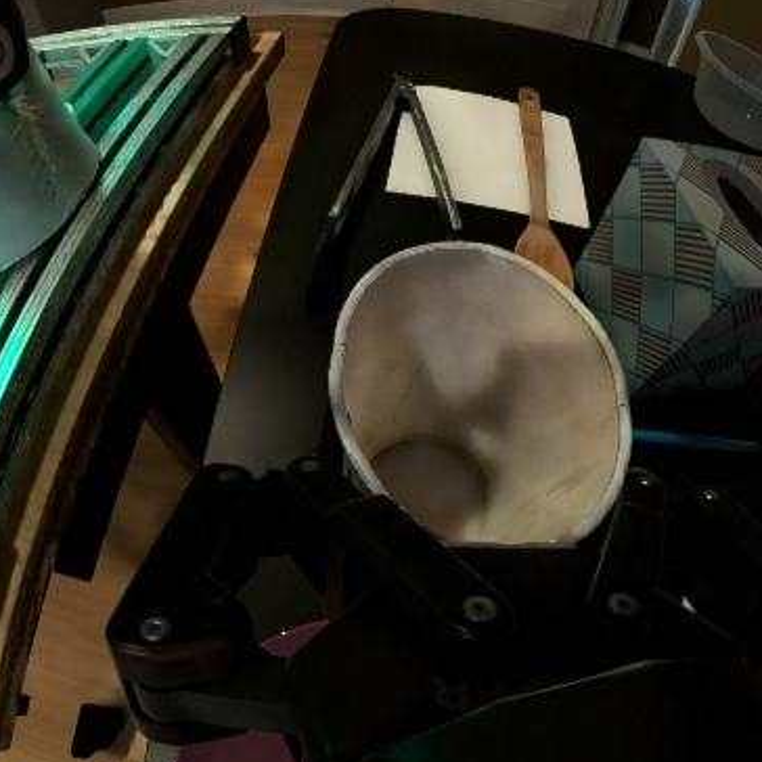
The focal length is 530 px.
How far are the pincers' tips from the patterned tissue box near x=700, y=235 in meters? Leave out the unit. 0.180
For alignment with the wooden spoon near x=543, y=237, is a rightward move of the end effector required? yes
Horizontal alignment with pixel x=107, y=258 requires moving which way, left or right? left
How far are the tips of the gripper jaws from pixel x=388, y=82 in meters? Leave out the unit. 0.448
Gripper vs the wooden spoon in the camera picture: move up or move down to point straight at it? up
